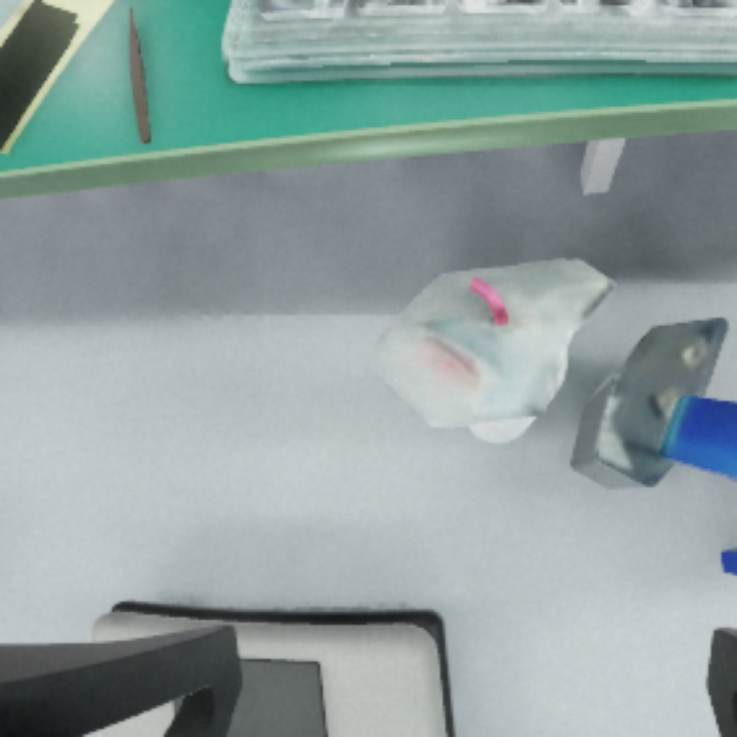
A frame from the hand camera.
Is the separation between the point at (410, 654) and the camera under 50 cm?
no
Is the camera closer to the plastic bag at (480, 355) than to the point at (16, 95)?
no
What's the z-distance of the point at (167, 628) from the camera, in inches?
That's 34.5 in.
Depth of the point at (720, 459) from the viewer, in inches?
Approximately 27.2 in.
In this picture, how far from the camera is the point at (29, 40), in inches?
Looks like 15.5 in.
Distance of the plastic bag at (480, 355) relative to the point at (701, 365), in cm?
My estimate is 33.3 cm.
